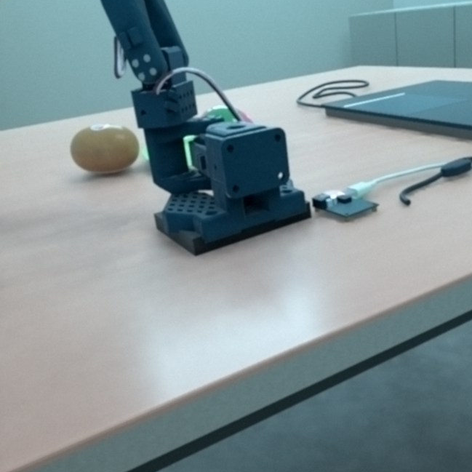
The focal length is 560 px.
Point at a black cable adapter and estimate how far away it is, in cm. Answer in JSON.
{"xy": [449, 170], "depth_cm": 48.3}
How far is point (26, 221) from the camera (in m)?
0.52
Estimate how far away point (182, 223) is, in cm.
40.5
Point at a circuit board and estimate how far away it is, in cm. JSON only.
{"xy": [350, 205], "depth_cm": 43.8}
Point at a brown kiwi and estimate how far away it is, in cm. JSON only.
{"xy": [102, 153], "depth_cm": 62.9}
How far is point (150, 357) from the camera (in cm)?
27.9
